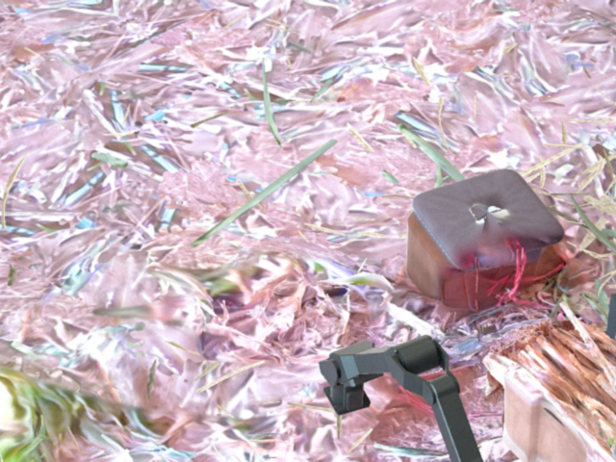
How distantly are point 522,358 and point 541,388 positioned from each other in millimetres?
177

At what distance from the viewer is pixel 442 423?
12.462 feet

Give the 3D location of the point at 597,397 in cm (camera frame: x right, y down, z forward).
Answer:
(48.7, 28.1, 405.5)

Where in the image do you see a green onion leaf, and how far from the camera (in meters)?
[615,248], 4.643 meters

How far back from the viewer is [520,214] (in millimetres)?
4500

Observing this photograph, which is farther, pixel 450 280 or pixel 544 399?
pixel 450 280

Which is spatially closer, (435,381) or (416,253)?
(435,381)

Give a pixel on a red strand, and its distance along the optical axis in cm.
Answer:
(511, 296), 448.6 cm

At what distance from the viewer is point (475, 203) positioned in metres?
4.522

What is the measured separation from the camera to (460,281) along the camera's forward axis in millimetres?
4466

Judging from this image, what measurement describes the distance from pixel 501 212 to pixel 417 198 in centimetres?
16.2

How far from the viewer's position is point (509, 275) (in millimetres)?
4512

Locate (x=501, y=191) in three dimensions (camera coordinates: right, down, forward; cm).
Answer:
(36.6, -7.5, 455.0)

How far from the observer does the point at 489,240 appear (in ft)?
14.580

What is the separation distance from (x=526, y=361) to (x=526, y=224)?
40.9 centimetres

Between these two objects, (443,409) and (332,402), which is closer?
(443,409)

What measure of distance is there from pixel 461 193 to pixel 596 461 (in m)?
0.822

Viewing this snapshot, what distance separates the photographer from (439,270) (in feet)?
14.594

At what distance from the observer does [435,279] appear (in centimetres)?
447.9
